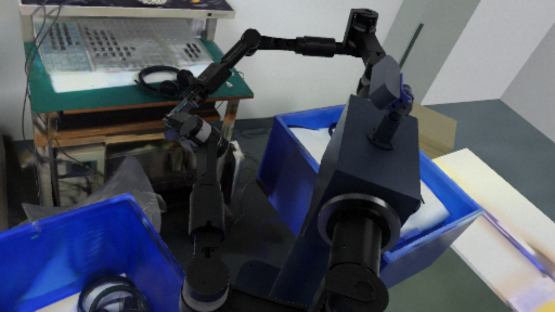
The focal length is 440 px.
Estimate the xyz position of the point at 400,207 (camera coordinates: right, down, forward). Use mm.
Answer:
(248, 104, 877)

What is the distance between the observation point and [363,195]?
2.762 ft

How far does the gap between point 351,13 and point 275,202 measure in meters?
0.80

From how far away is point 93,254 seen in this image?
1.26 metres

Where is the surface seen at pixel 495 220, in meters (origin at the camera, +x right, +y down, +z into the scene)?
(0.986, 0.291, 1.967)

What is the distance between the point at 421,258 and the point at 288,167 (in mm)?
587

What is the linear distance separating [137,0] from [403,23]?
5.626 ft

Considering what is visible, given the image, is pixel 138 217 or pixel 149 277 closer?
pixel 138 217

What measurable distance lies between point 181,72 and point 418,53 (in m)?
1.79

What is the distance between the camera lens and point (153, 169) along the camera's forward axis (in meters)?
1.97

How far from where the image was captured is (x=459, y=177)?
2141mm

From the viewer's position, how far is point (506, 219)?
1.99m

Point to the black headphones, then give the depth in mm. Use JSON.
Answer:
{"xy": [169, 87], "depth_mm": 1493}

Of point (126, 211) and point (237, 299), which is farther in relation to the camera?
point (126, 211)

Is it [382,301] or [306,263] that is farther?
[306,263]

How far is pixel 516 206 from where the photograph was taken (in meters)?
2.09

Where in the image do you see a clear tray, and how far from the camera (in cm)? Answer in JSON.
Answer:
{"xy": [142, 38], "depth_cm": 172.4}

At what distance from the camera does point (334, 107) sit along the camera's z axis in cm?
184.4

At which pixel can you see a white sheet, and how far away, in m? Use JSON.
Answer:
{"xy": [115, 77], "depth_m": 1.547}

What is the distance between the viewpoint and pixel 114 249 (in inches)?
51.54
